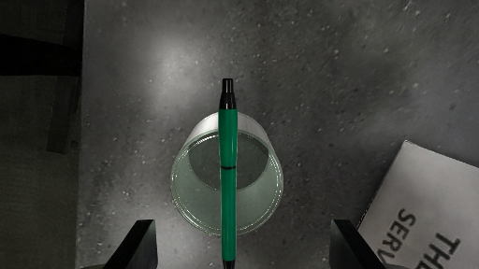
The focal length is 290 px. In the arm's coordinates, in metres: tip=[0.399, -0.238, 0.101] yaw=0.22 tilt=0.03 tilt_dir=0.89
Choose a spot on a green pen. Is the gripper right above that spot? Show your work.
Green pen: at (229, 196)
Spot straight below the gripper: (239, 180)
Offset right in the picture ≈ -0.006 m
Offset up in the picture ≈ -0.006 m
Picture right, in the arm's axes = (cos(yaw), sin(yaw)) = (cos(0.22), sin(0.22)) = (0.976, 0.218)
Picture up, in the arm's axes = (-sin(yaw), cos(yaw)) = (-0.218, 0.976)
Move = offset right × picture right + offset up × picture up = -0.006 × (0.976, 0.218) + (-0.006) × (-0.218, 0.976) = (-0.005, -0.007) m
Goal = tip + move = (0.399, -0.238) + (-0.005, -0.007) = (0.394, -0.245) m
Length of the move = √((-0.005)² + (-0.007)²) = 0.009 m
Lined up (within 0.02 m)? 0.009 < 0.02, so yes
